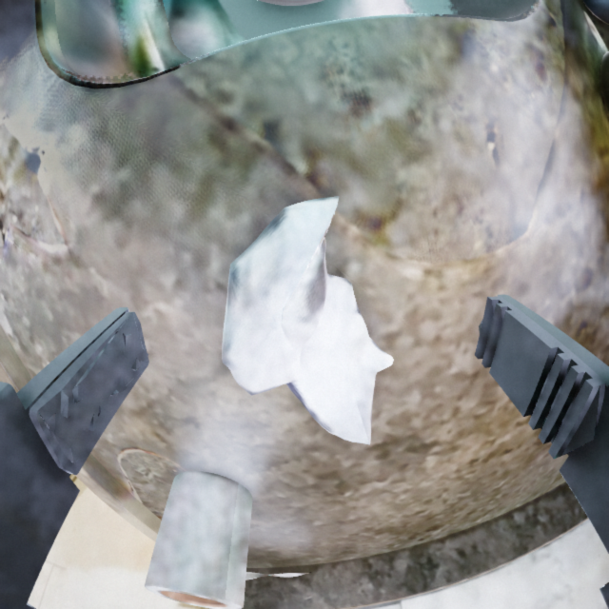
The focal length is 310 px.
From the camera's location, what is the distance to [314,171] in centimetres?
12.2

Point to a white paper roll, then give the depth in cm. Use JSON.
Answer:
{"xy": [184, 557], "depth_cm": 14.1}

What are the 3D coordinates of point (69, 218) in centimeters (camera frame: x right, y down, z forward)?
(-12.2, -4.5, 12.4)

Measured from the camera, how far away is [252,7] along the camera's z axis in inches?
6.62

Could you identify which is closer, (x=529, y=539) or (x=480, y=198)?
(x=480, y=198)

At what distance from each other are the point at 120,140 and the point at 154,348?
111mm

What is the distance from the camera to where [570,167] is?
0.116 meters

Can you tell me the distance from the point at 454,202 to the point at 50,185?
20.4cm

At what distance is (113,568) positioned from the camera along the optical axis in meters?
0.339

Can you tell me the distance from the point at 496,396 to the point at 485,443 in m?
0.057

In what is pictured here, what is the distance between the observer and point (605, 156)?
110mm

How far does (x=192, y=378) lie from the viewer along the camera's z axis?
6.59 inches

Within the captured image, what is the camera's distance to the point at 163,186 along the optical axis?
0.401 feet

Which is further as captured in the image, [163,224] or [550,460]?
[550,460]

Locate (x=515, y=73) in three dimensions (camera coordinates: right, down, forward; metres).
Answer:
(0.104, -0.114, 0.097)

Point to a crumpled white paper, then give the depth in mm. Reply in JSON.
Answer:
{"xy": [276, 321], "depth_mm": 112}

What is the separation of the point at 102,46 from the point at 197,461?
1.037 ft

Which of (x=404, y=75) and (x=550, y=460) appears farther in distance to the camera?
(x=550, y=460)

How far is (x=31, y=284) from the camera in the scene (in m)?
0.139
